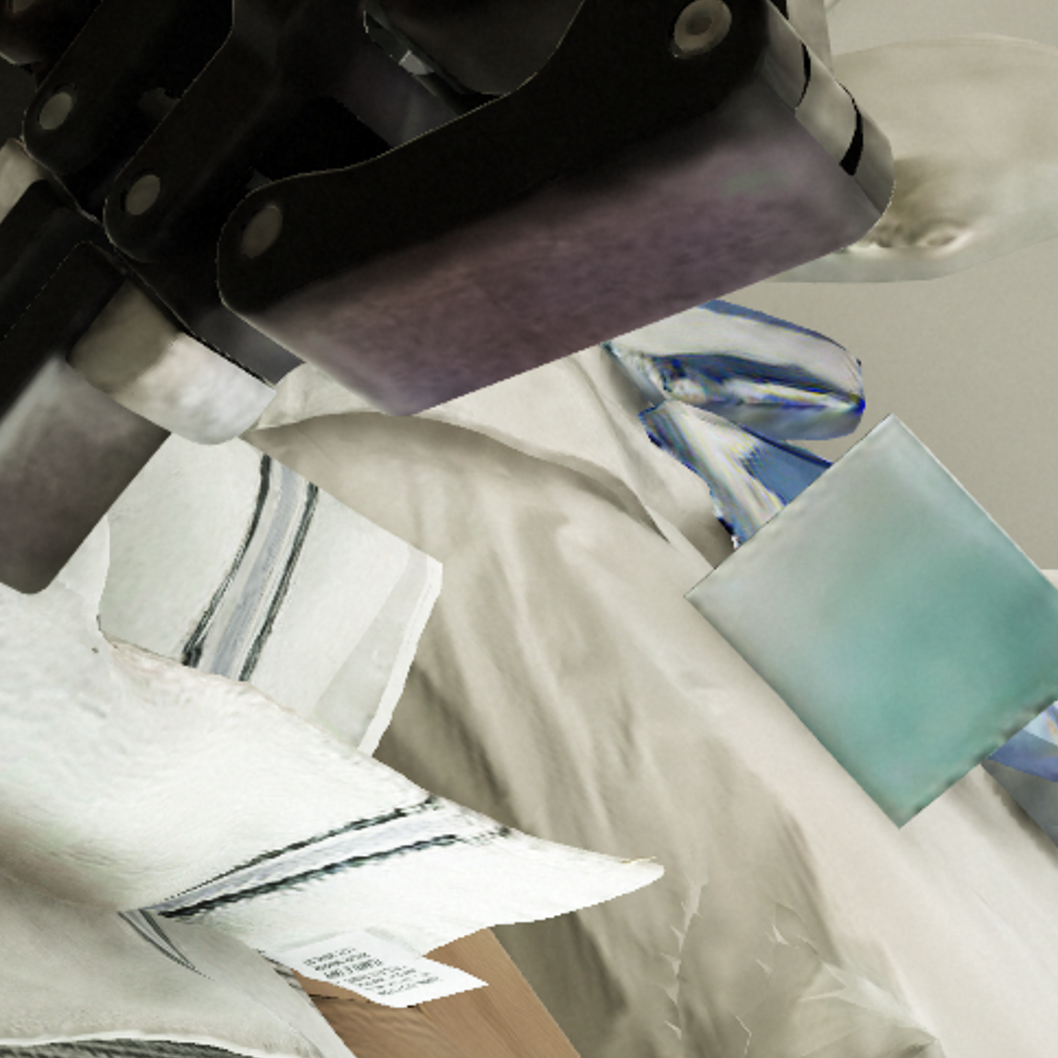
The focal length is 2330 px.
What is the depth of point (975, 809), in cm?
121.9
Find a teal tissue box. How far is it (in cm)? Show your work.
Pixel: (868, 566)
Edge pixels: (788, 503), (1007, 740)
Size in the image = √((1007 - 788)² + (740 - 503)²) = 323 px
Physical size ≈ 12.6 cm
Depth = focal length · physical size / size in the image = 2330 · 12.6 / 323 = 90.9 cm
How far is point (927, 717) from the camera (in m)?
0.924
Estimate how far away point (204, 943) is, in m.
0.395
